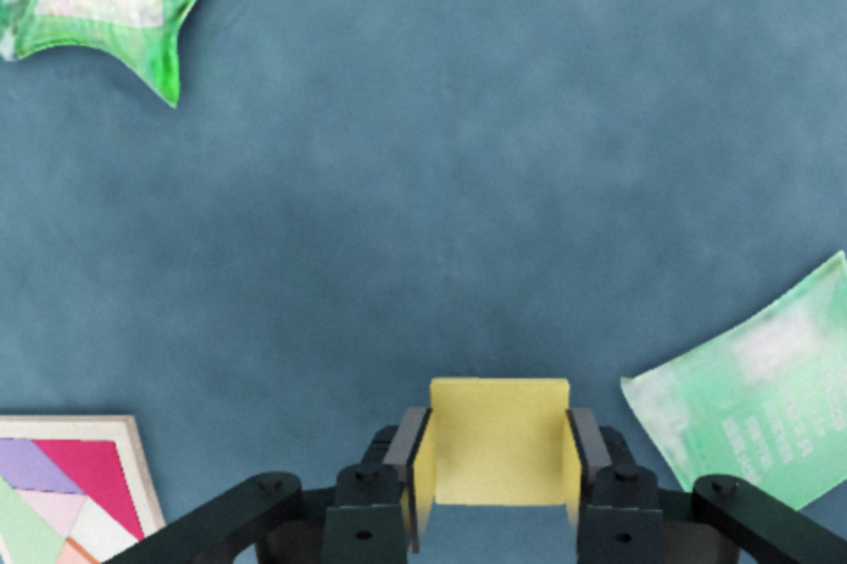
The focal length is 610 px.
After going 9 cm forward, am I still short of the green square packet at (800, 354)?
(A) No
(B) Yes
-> A
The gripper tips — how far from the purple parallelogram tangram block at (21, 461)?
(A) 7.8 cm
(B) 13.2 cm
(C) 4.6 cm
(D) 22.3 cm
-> D
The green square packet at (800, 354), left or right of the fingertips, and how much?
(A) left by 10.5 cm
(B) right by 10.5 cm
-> B
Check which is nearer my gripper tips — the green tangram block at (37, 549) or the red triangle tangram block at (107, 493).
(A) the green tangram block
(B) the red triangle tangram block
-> B
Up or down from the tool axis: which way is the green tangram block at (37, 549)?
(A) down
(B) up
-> A
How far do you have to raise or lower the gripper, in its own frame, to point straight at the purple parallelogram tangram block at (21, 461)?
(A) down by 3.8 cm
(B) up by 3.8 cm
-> A
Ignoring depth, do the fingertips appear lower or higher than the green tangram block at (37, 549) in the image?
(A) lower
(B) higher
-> B
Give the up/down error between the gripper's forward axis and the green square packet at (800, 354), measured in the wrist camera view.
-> Up by 1.2 cm
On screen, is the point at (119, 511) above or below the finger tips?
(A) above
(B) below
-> B
